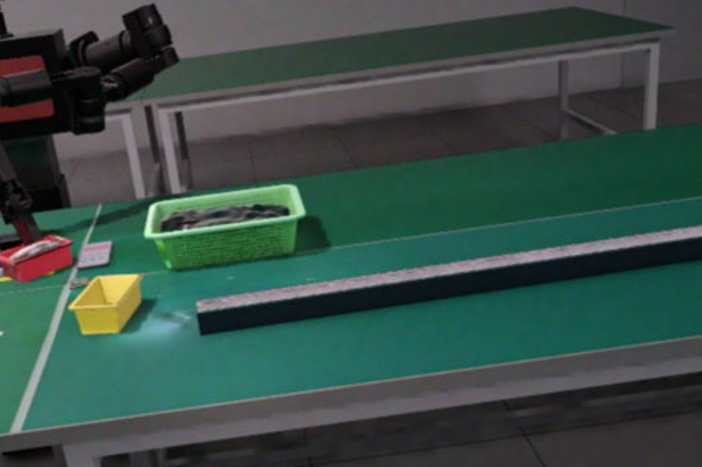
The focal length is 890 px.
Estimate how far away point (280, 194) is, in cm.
204.8
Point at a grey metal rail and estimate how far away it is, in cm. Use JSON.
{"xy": [369, 289], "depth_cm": 155.3}
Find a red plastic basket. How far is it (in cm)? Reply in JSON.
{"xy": [56, 258], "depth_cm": 195.7}
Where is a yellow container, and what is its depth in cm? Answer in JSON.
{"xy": [94, 315], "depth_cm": 160.1}
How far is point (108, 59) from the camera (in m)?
2.409
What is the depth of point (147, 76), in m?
2.297
